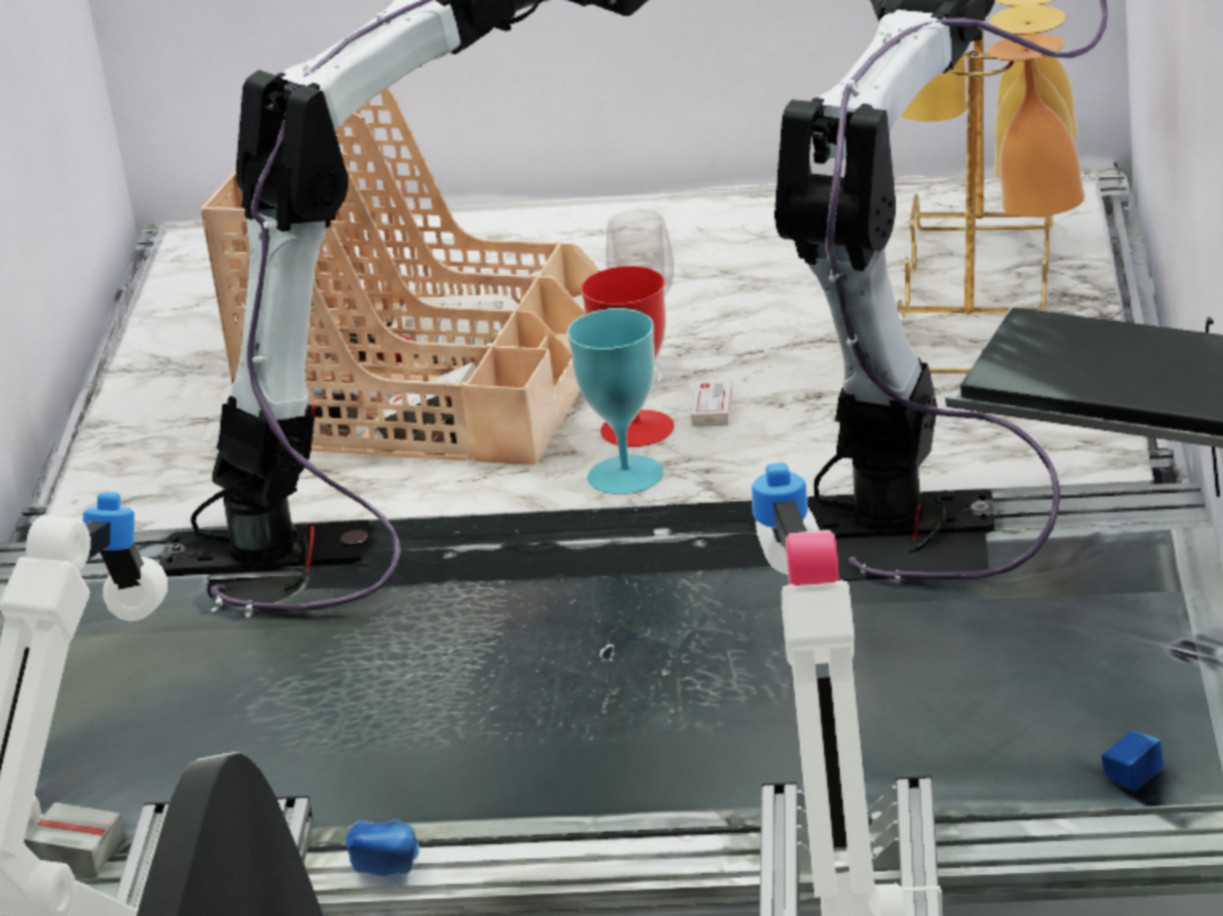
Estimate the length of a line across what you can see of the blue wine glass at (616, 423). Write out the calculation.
True size ≈ 18.4 cm
Opposite edges: (608, 309), (622, 494)
Apparent size = √((622 - 608)² + (494 - 309)²) = 186 px
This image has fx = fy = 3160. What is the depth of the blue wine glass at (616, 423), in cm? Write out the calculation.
Depth = focal length × true size / apparent size = 3160 × 18.4 / 186 = 312.6 cm
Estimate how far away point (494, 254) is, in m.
3.634
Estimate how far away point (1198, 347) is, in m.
2.506
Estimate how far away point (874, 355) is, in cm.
290.2
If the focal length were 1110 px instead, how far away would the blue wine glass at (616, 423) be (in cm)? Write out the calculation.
Depth = focal length × true size / apparent size = 1110 × 18.4 / 186 = 109.8 cm
